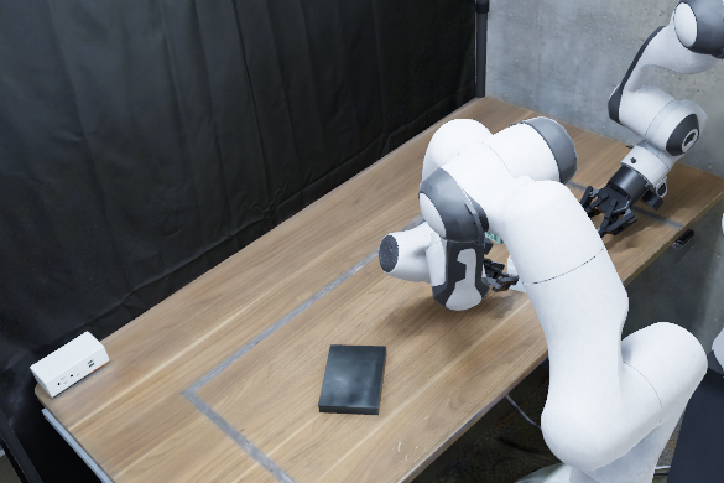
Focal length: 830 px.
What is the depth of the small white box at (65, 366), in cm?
166.0
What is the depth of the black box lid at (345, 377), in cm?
163.2
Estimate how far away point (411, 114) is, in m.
2.23
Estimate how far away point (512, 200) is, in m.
1.03
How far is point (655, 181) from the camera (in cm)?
173.3
